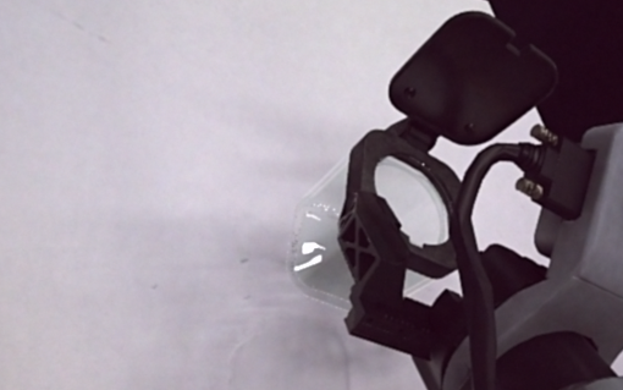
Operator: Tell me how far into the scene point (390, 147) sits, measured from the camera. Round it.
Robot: 0.32 m
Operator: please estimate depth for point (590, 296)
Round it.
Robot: 0.17 m
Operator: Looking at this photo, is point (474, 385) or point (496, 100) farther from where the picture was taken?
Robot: point (496, 100)
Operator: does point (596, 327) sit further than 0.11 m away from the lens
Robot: yep
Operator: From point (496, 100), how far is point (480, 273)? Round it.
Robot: 0.19 m
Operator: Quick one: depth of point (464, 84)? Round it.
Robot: 0.31 m
